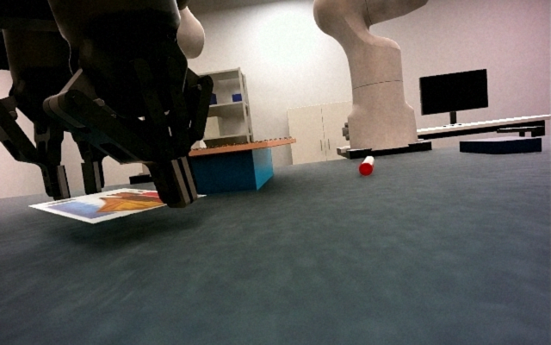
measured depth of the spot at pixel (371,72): 616 millimetres
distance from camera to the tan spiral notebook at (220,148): 356 millimetres
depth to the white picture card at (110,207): 240 millimetres
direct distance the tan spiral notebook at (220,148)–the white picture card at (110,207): 147 millimetres
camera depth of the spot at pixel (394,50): 611 millimetres
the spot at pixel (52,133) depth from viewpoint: 287 millimetres
